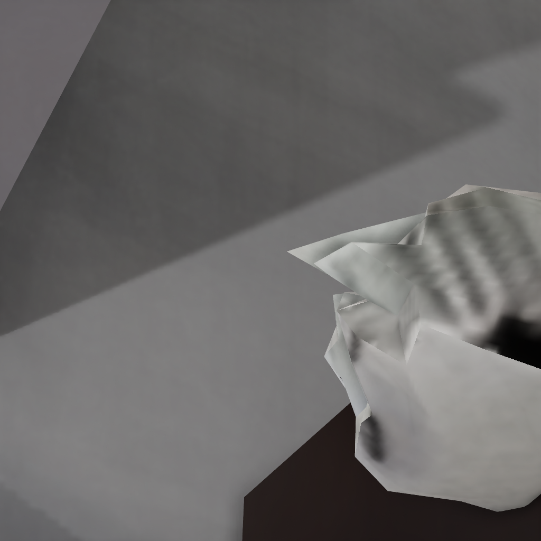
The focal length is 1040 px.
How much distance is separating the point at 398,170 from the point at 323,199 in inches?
3.17

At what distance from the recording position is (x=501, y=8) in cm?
90.7

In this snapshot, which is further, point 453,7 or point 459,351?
point 453,7

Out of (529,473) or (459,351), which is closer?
(459,351)

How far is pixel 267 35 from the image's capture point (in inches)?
27.43

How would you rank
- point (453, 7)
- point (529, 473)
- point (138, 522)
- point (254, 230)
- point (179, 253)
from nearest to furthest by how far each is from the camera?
point (529, 473)
point (138, 522)
point (179, 253)
point (254, 230)
point (453, 7)

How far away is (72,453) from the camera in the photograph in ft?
1.436

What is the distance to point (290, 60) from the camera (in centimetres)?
69.3

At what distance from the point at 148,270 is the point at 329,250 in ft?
0.904

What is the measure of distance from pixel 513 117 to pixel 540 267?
1.926 ft

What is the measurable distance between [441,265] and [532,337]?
2.7cm

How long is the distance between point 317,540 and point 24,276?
192 mm

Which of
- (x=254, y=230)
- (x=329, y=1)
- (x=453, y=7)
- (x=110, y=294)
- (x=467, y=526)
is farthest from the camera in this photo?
(x=453, y=7)

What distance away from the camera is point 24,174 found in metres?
0.515

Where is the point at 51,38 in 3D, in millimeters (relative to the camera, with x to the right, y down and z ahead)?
(-62, -66, 296)

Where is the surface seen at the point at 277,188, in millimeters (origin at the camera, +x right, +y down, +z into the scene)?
(4, -48, 608)

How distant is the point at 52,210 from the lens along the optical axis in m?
0.510

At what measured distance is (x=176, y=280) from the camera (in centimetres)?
52.5

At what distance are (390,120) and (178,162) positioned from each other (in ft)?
0.637

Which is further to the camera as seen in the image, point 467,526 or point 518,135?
point 518,135

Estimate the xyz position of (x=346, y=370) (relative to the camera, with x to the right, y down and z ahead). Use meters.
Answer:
(0.019, 0.025, 0.262)

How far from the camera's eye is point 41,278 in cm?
48.3

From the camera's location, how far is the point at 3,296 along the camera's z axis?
46.6 centimetres
